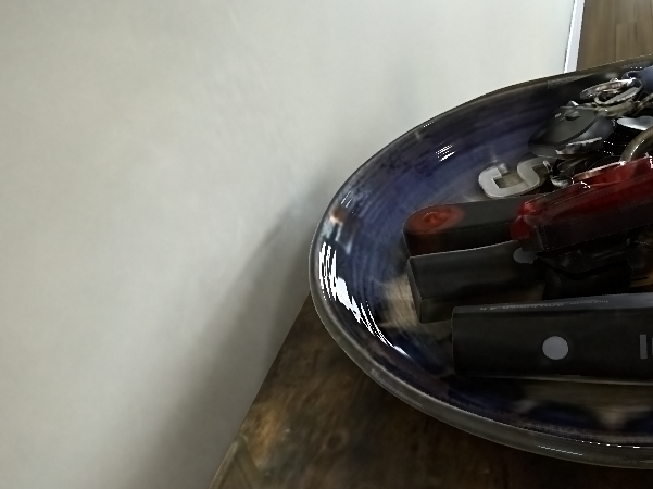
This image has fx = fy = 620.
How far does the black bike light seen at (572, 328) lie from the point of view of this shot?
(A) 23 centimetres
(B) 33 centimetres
(A) 23 centimetres
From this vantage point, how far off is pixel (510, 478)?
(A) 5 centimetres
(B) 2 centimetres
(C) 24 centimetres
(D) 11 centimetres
(C) 24 centimetres
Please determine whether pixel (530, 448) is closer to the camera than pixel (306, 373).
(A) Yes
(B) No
(A) Yes
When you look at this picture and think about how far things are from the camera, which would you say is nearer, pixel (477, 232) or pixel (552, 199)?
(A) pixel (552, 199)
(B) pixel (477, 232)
(A) pixel (552, 199)
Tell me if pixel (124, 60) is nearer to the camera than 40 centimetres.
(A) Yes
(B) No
(A) Yes
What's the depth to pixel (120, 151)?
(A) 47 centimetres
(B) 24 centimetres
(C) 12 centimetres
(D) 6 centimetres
(B) 24 centimetres
